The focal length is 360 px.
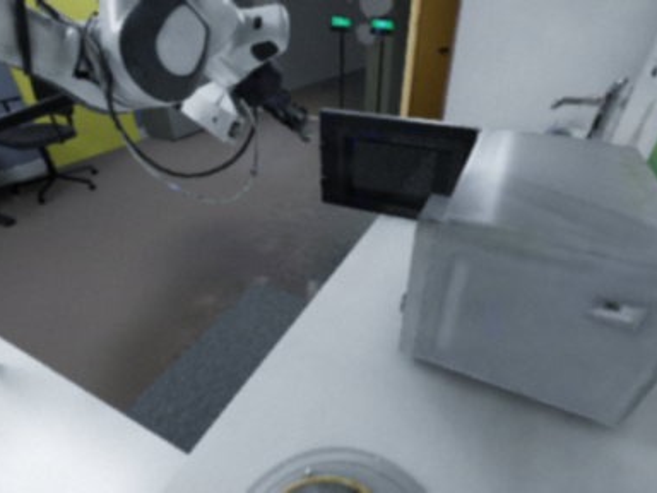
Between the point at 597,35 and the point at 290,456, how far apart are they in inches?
55.46

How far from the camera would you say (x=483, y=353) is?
469 millimetres

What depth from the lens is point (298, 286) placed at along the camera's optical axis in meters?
2.082

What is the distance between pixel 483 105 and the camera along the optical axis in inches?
51.73

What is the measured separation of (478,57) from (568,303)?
1165 mm

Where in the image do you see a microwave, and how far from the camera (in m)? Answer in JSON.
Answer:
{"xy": [551, 250], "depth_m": 0.364}

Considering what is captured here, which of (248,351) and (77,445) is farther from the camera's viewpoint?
(248,351)

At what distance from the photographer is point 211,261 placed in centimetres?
230.4

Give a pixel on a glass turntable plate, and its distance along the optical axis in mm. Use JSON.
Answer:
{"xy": [378, 475], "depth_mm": 414}

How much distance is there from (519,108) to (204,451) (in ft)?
4.559

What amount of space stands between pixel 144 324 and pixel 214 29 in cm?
177.6

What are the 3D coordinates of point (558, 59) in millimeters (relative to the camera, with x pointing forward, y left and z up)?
(1142, -755, 613)

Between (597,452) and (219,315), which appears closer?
(597,452)

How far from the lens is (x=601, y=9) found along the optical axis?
103.6 centimetres

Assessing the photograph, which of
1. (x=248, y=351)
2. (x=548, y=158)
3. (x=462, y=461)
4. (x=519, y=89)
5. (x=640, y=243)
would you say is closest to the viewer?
(x=640, y=243)

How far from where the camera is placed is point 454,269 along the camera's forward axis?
1.388 ft

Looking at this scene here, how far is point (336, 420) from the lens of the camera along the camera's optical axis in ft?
1.581

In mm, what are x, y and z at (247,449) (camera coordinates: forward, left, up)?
(455, 101, -254)

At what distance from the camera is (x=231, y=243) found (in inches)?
96.89
